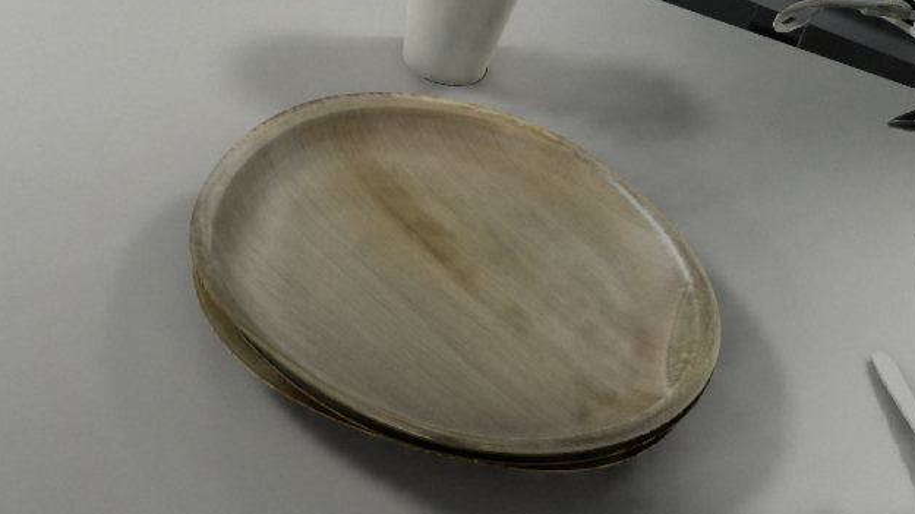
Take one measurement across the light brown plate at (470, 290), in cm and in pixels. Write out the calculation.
Actual size ≈ 26.2 cm
Opposite edges: (224, 156), (698, 393)
Size in pixels = √((698 − 224)² + (393 − 156)²) = 530 px
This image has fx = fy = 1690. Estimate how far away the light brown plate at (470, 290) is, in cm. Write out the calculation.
Distance = focal length × actual size ÷ size in pixels = 1690 × 26.2 ÷ 530 = 83.5 cm
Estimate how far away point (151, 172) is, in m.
0.900
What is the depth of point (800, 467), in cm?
82.3
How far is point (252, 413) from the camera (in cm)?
78.1
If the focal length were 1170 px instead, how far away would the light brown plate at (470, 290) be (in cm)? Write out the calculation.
Distance = focal length × actual size ÷ size in pixels = 1170 × 26.2 ÷ 530 = 57.8 cm
